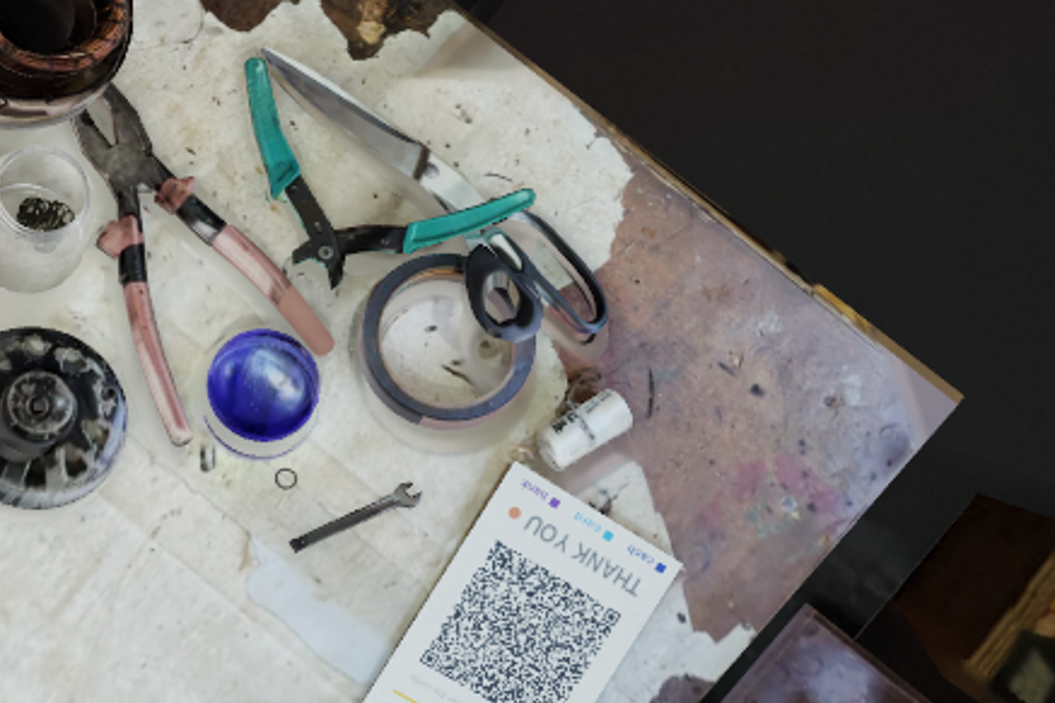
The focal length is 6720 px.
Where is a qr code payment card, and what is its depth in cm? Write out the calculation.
Pixel: (474, 692)
Endpoints: (430, 599), (593, 702)
Size in pixels = √((593 - 430)² + (702 - 599)²) = 193 px
Physical size ≈ 12.6 cm
Depth = focal length · physical size / size in pixels = 6720 · 12.6 / 193 = 438.7 cm
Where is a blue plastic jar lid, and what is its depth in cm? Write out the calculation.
Pixel: (257, 397)
Endpoints: (212, 360), (313, 410)
Size in pixels = √((313 - 212)² + (410 - 360)²) = 113 px
Physical size ≈ 7.4 cm
Depth = focal length · physical size / size in pixels = 6720 · 7.4 / 113 = 440.1 cm
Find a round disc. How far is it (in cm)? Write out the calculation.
Pixel: (63, 394)
Endpoints: (33, 326), (33, 509)
Size in pixels = 509 - 326 = 183 px
Physical size ≈ 12.4 cm
Depth = focal length · physical size / size in pixels = 6720 · 12.4 / 183 = 455.3 cm
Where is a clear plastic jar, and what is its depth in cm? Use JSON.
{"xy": [18, 271], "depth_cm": 438.5}
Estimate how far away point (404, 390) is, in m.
4.424
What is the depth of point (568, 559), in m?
4.424
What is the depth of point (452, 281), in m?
4.472
